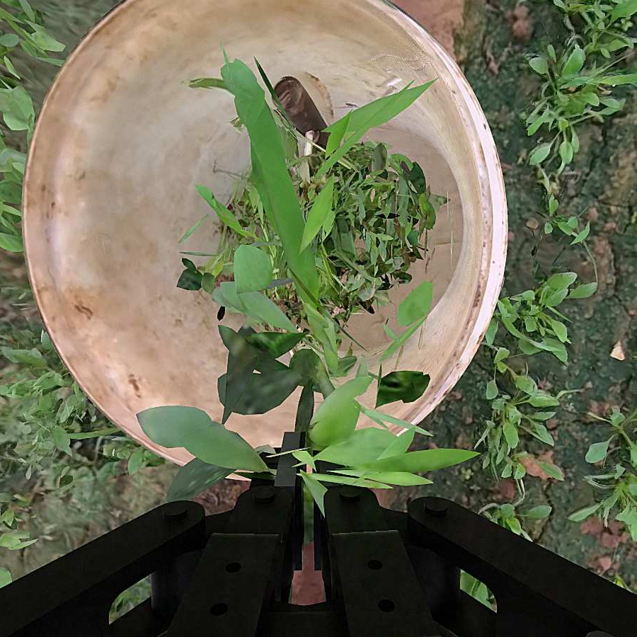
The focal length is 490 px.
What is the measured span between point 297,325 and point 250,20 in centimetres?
24.9

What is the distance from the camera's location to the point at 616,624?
0.243 ft

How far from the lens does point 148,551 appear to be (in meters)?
0.093

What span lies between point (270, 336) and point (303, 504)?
0.059 m

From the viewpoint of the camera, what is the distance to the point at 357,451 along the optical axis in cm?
12.2

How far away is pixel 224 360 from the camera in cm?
39.3

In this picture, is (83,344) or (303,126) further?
(303,126)

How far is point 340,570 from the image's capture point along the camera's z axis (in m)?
0.080

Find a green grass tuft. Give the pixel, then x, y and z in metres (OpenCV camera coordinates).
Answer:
(219, 208), at (-0.083, -0.092, 0.409)

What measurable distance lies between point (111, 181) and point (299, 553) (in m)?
0.292

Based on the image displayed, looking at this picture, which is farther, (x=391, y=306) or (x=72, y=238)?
(x=391, y=306)

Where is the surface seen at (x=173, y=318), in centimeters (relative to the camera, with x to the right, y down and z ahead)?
(-11.3, 0.0, 38.3)

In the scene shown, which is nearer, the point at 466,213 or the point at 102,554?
the point at 102,554

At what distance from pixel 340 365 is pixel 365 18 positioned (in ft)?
0.576

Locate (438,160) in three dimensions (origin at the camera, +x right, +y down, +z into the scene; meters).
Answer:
(0.109, -0.144, 0.439)

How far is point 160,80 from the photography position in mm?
303

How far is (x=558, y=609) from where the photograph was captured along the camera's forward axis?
0.257 feet

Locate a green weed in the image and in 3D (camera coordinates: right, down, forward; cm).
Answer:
(197, 437), at (-3.1, 3.1, 12.8)

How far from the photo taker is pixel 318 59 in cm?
31.7
